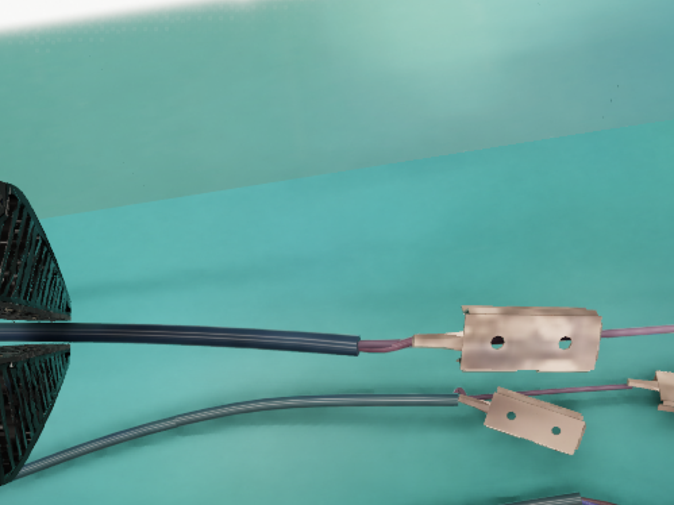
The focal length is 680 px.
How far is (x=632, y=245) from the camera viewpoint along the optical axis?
0.294 meters

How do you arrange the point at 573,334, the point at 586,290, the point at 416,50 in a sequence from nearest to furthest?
the point at 573,334, the point at 586,290, the point at 416,50

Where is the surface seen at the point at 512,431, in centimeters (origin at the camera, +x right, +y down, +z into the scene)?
(7.0, 7.1, 26.3)

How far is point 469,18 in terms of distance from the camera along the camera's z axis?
1.026 feet

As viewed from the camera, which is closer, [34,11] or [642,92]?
[642,92]

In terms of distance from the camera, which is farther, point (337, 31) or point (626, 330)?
point (337, 31)

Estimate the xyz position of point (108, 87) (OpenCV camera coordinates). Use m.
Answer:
(-0.105, -0.076, 0.322)

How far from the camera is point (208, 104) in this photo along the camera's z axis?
0.317m

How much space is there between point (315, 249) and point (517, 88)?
11.6 cm

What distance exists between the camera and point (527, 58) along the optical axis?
0.308 m

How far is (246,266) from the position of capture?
30.5 cm

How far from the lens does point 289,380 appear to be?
0.298 metres

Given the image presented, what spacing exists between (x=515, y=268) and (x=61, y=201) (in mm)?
207

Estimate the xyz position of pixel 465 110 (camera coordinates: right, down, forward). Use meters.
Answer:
(0.058, -0.064, 0.308)

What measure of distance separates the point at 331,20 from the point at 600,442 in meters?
0.223

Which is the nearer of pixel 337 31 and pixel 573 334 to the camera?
pixel 573 334

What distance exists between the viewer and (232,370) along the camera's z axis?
0.300 m

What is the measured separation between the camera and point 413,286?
0.299 meters

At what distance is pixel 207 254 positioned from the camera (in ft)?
1.009

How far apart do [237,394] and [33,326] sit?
0.126 m

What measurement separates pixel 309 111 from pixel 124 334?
164mm

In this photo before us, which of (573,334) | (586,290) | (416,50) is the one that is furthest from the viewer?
(416,50)

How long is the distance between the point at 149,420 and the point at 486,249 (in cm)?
16.8
